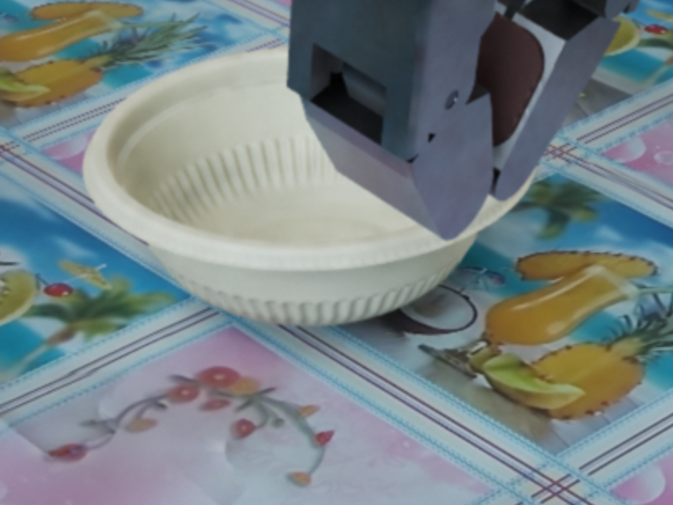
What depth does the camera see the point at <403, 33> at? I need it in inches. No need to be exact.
18 inches
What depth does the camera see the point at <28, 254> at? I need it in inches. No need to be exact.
30 inches
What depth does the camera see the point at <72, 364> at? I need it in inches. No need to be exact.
28 inches
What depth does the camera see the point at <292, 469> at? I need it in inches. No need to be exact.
26 inches
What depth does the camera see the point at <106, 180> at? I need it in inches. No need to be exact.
28 inches
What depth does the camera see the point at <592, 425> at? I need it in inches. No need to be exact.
26 inches
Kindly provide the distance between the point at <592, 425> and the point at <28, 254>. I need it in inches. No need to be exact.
8 inches
